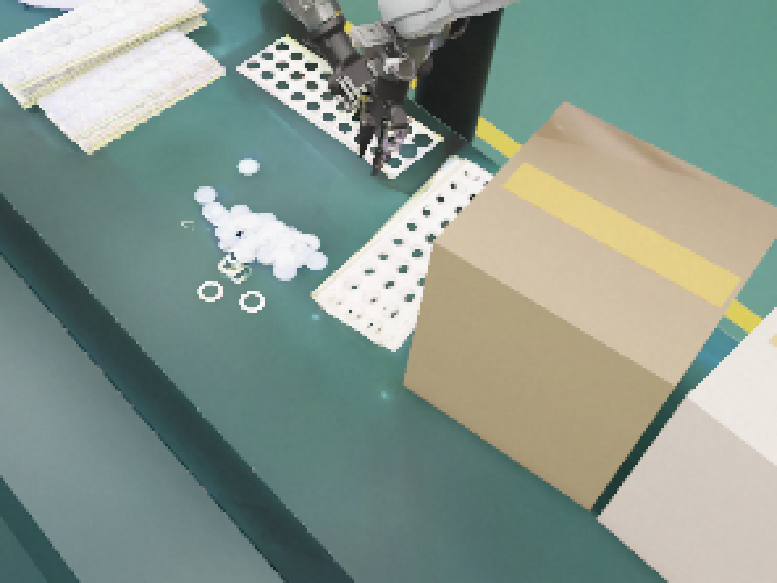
What's the actual width of the brown cardboard box located at [534, 347]? (Unit: millimetres)
Just about 273mm.
Give me the longest visible dimension of the brown cardboard box located at [534, 347]. (Unit: millimetres)
I make the brown cardboard box located at [534, 347] about 399mm.
Tell me the distance from the camera to the brown cardboard box located at [534, 347]. (Unit: millimetres)
Depth: 974mm.
